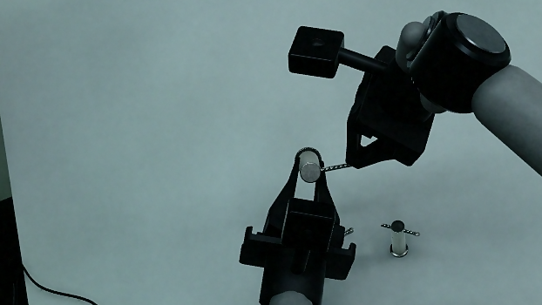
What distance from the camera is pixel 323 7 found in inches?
72.19

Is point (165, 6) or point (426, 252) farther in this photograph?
point (165, 6)

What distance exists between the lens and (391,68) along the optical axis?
1460 millimetres

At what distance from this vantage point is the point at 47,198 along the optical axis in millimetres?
1769

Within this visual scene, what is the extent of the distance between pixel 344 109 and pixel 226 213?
169 millimetres

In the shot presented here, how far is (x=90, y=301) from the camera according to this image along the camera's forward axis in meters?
1.715

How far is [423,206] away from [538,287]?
5.66 inches

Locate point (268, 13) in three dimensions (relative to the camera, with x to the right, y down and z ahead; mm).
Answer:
(-2, -150, 1836)

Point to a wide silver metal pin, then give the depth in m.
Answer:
(309,165), 1.564 m

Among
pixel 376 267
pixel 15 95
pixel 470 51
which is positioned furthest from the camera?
pixel 15 95

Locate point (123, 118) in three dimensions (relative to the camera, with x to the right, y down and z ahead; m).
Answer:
(-0.157, -0.036, 1.800)

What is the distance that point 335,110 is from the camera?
1.782 meters

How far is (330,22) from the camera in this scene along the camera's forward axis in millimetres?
1825

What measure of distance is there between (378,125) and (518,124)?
0.185 metres

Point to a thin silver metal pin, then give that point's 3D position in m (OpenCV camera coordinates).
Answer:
(397,242), at (0.125, 0.089, 1.675)

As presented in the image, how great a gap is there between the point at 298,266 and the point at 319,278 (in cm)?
3.4

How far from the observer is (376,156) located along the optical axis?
153.6cm

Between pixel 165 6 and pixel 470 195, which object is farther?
pixel 165 6

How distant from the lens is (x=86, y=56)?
1835 millimetres
